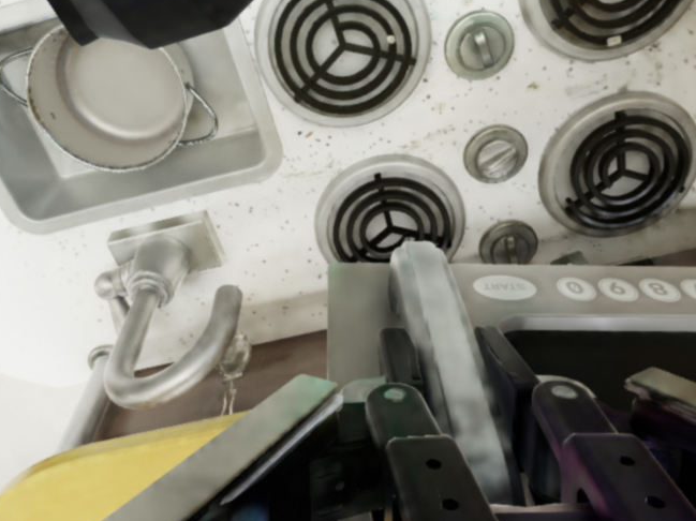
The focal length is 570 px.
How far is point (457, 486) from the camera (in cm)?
8.3
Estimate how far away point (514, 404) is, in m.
0.128
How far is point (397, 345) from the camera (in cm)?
14.8
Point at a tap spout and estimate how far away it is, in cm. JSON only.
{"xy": [126, 356], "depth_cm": 38.6}
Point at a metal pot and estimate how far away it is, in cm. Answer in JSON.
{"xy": [118, 89], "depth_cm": 51.9}
